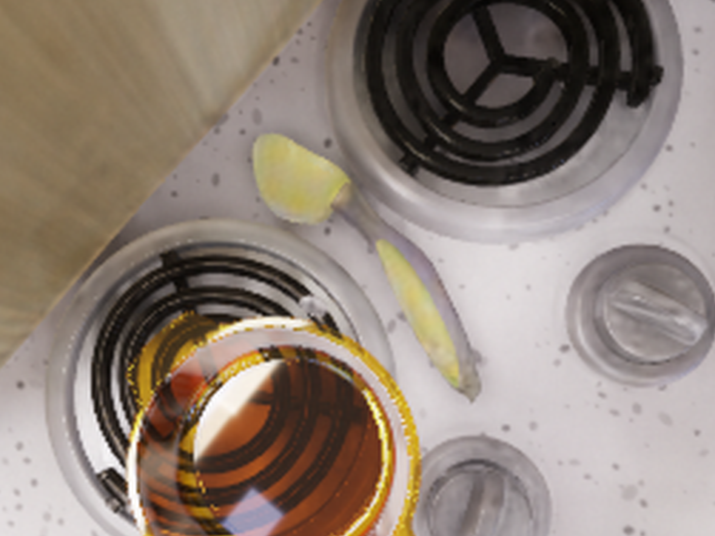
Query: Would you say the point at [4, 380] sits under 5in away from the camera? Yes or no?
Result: no
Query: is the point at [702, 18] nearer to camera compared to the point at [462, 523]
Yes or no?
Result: no
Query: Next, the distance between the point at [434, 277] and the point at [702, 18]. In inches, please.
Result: 5.8in
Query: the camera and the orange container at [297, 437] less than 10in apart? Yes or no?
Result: yes
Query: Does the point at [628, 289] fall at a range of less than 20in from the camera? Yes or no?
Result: yes
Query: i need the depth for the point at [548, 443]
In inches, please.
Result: 8.7in
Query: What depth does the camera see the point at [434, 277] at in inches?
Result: 9.0in
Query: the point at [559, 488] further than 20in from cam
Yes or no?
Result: no
